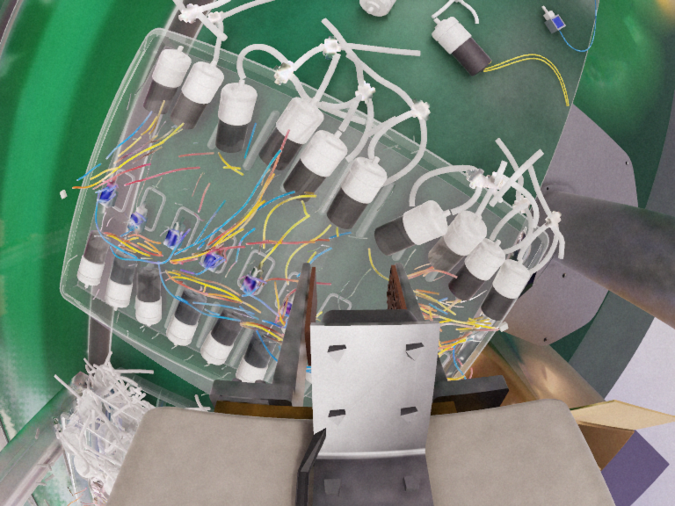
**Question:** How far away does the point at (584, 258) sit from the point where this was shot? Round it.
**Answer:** 18 inches

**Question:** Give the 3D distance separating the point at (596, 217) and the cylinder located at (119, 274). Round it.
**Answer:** 27 inches

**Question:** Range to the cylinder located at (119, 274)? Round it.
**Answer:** 11 inches

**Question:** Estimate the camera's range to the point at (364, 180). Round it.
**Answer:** 9 inches

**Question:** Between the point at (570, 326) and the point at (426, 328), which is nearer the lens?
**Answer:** the point at (426, 328)

